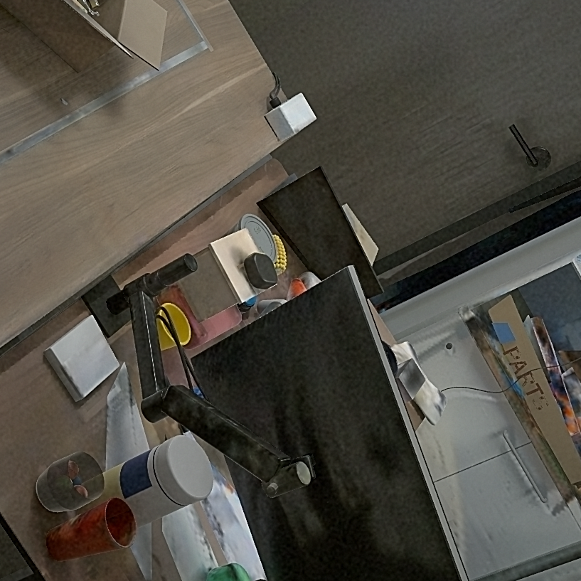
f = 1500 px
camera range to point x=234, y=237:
2.9 meters.
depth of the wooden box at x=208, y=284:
2.8 meters.
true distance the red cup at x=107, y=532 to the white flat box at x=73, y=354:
0.4 meters.
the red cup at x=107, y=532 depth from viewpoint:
2.3 meters.
